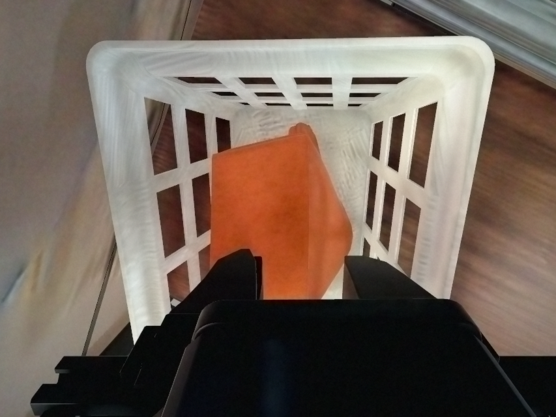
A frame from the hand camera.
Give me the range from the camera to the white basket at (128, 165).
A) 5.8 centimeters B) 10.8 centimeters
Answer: B
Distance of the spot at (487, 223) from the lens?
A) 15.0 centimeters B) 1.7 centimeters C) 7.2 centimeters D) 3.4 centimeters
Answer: A
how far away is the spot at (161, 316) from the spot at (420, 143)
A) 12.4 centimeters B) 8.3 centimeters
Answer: A
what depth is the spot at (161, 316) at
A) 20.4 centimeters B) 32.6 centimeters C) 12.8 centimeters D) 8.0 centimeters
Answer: C
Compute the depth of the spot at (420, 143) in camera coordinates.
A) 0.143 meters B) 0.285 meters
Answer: A
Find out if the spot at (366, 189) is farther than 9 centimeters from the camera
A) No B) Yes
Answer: B
